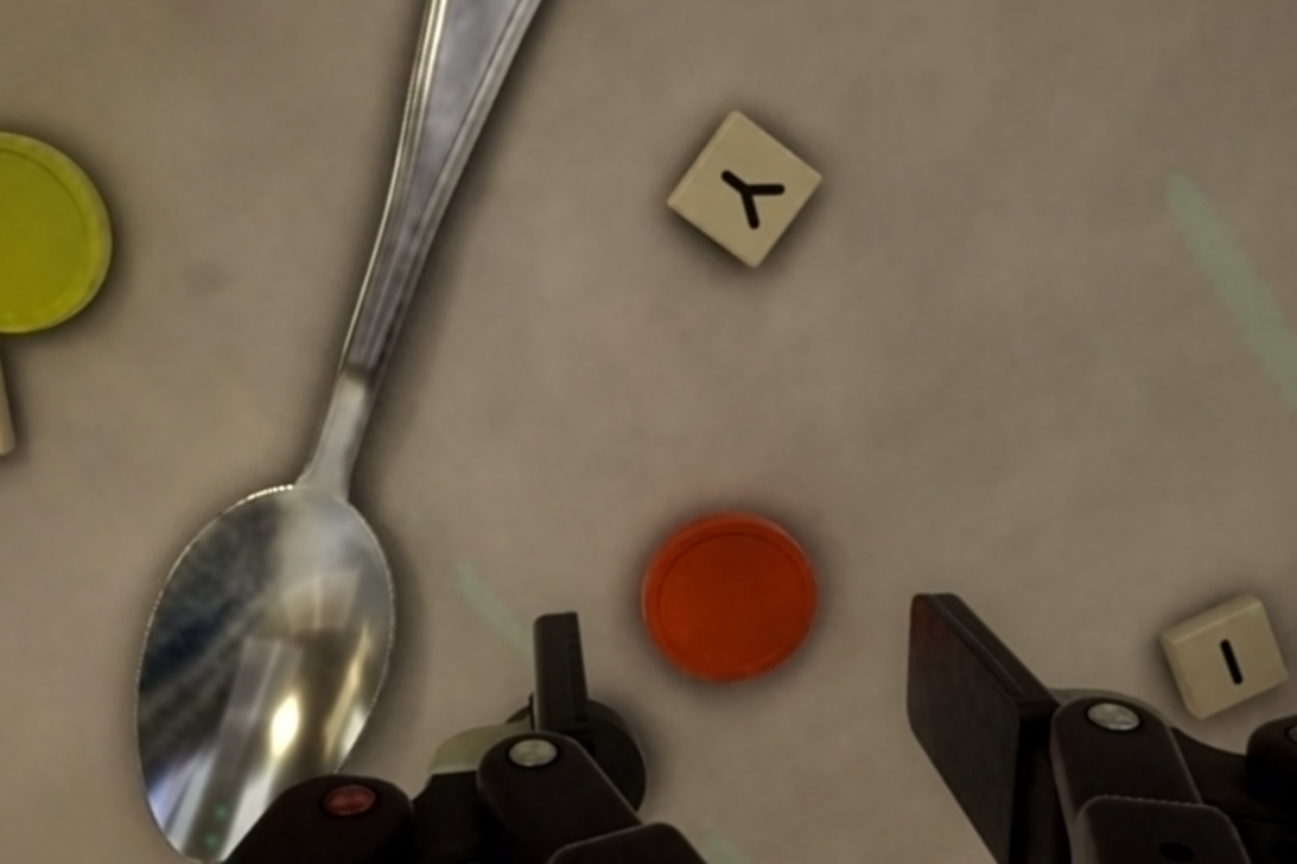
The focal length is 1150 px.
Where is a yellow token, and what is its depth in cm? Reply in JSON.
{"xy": [4, 222], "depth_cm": 19.0}
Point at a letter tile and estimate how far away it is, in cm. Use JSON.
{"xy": [1239, 658], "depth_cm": 22.4}
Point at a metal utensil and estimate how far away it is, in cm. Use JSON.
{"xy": [215, 698], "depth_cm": 21.3}
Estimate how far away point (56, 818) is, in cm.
22.7
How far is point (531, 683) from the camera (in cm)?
22.5
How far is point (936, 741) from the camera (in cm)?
15.8
